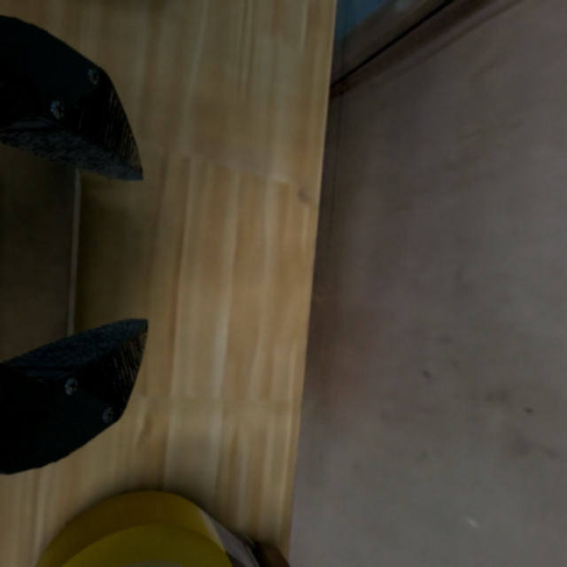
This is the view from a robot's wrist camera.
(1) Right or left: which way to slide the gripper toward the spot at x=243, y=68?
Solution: right
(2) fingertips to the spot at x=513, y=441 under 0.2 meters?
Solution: No
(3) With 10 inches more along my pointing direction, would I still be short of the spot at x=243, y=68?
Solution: No
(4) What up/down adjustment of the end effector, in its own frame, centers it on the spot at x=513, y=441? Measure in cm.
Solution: down 15.7
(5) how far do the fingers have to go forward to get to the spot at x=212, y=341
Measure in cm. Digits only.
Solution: 12.6
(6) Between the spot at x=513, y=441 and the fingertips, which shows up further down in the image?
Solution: The spot at x=513, y=441
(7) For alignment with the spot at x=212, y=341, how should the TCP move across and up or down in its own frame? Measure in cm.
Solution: left 0.4, down 7.0
